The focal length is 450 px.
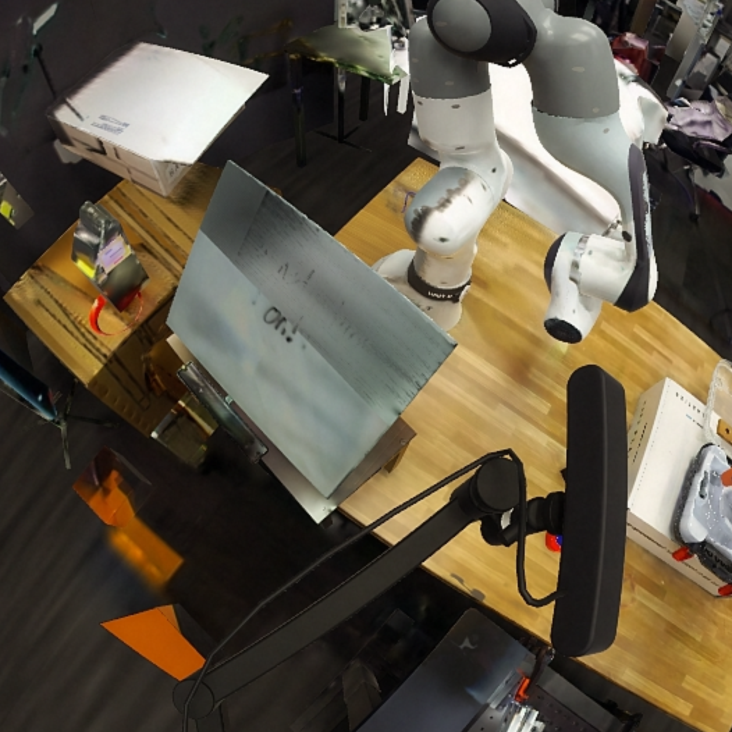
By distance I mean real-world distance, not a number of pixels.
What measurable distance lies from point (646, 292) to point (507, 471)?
1.478ft

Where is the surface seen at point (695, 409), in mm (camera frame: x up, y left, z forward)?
(-83, -733, 818)

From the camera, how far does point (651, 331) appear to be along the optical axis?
1030mm

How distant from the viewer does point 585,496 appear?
0.231 metres

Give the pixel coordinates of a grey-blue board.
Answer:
(362, 361)

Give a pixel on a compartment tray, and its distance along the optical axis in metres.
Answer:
(715,519), 0.679 metres

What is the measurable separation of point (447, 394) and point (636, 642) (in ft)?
2.252

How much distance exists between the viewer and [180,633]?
1.077 meters

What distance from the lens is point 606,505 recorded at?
218 mm

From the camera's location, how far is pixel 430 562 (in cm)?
77.1

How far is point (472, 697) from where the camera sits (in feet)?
1.985

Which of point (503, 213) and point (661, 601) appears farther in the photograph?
point (503, 213)

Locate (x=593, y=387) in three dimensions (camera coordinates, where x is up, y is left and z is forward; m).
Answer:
(-0.011, -0.140, 0.253)

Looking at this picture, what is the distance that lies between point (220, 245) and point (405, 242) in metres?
0.582

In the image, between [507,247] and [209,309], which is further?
[507,247]

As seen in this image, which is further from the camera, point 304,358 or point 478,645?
point 478,645

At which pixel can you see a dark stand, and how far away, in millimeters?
(315,501), 617 millimeters

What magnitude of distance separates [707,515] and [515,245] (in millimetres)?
789

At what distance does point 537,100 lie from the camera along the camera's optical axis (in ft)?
1.481

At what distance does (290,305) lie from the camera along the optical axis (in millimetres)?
567
